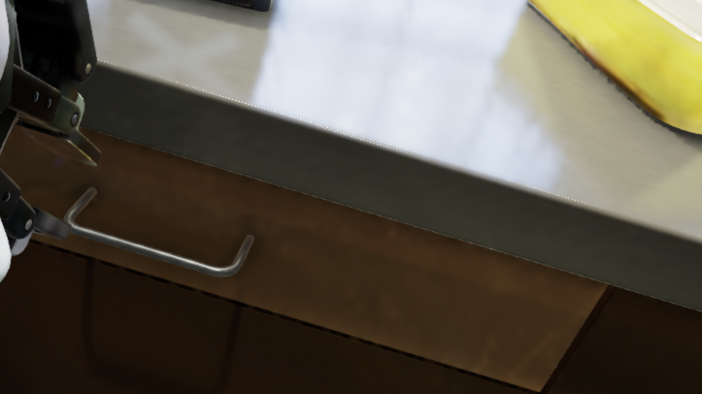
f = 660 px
The scene depth at pixel (446, 328) is 40 cm.
Comparing pixel (421, 16) and pixel (409, 262), the more distant object is pixel (421, 16).
From where the picture was taken, pixel (240, 372) is about 45 cm away.
Pixel (421, 16) and pixel (9, 187) sit about 33 cm from each other.
